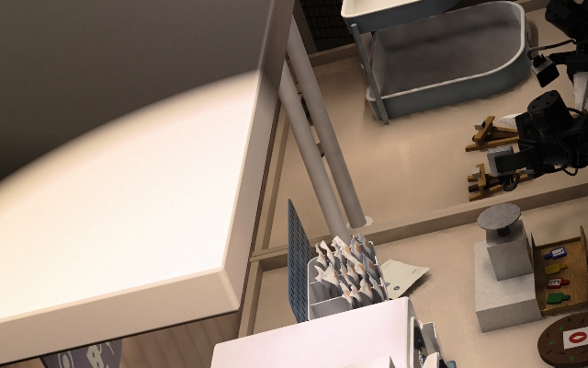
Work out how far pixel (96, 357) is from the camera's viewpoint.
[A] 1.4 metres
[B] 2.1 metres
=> [B]
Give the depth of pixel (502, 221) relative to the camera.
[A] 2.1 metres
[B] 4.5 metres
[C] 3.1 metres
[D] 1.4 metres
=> [C]
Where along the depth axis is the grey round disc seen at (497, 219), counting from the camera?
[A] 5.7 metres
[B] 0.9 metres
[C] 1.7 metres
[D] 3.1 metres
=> [D]
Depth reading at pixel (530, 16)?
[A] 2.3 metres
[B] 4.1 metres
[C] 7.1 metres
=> [B]
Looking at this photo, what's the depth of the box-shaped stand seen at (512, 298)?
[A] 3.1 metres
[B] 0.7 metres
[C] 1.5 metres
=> [A]
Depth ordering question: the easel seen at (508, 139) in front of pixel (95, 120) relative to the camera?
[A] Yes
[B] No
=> [B]
